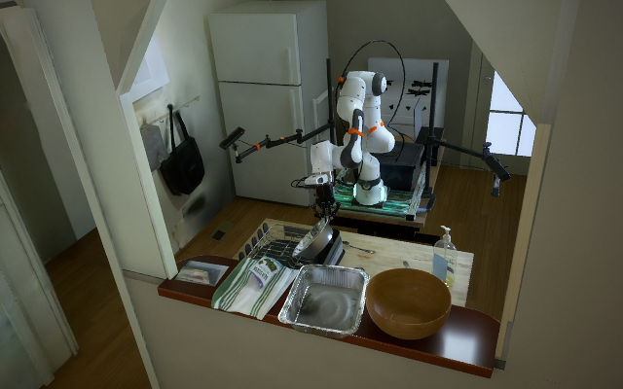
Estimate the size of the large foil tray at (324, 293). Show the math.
Physical size ≈ 26.3 cm
Opposite edges: (289, 293), (363, 307)
Size in the image = √((363 - 289)² + (307 - 293)²) = 75 px
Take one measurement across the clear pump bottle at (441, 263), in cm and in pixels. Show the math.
Physical size ≈ 9.7 cm
Opposite edges: (432, 262), (456, 265)
Size in the image = √((456 - 432)² + (265 - 262)²) = 24 px
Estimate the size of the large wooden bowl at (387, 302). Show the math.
Physical size ≈ 27.9 cm
Opposite edges: (366, 303), (451, 303)
Size in the image = 451 - 366 = 85 px
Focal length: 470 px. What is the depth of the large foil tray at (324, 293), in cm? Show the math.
Distance = focal length · physical size / size in the image = 470 · 26.3 / 75 = 164.8 cm
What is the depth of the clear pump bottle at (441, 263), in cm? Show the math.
Distance = focal length · physical size / size in the image = 470 · 9.7 / 24 = 190.0 cm
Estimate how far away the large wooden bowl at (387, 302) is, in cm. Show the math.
Distance = focal length · physical size / size in the image = 470 · 27.9 / 85 = 154.3 cm
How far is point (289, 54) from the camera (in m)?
3.581
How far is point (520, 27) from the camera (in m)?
1.004
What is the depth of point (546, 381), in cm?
142.3
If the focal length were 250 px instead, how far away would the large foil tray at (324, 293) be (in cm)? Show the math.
Distance = focal length · physical size / size in the image = 250 · 26.3 / 75 = 87.7 cm
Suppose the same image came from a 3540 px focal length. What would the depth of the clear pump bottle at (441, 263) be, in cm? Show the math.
Distance = focal length · physical size / size in the image = 3540 · 9.7 / 24 = 1430.8 cm
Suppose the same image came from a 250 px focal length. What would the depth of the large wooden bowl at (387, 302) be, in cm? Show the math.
Distance = focal length · physical size / size in the image = 250 · 27.9 / 85 = 82.1 cm
